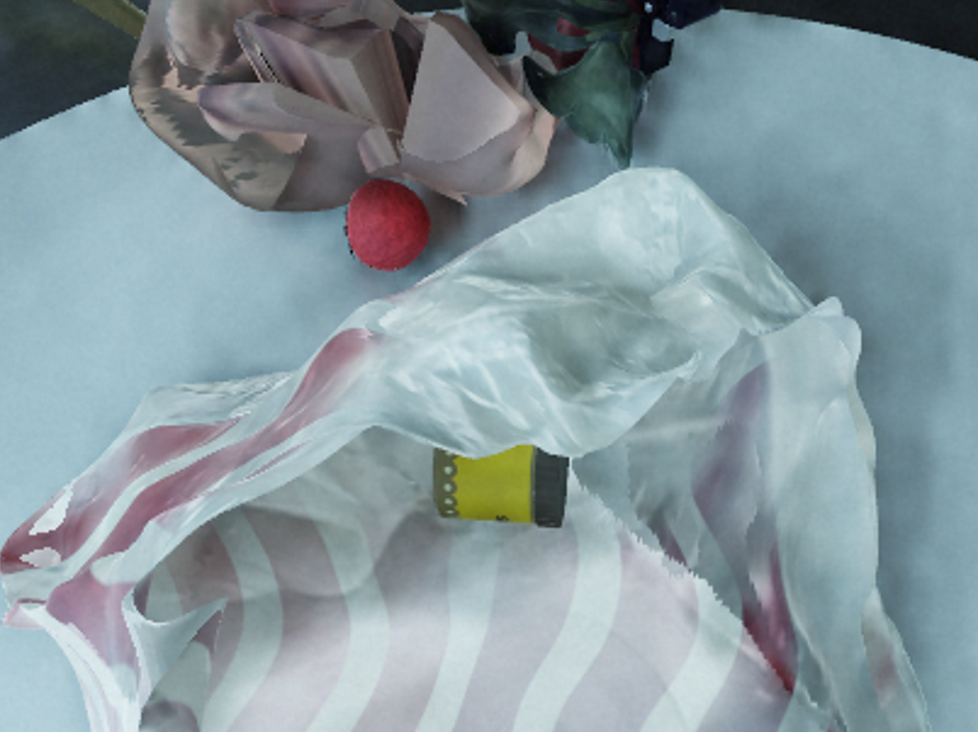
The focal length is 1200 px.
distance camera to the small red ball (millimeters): 587
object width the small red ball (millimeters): 43
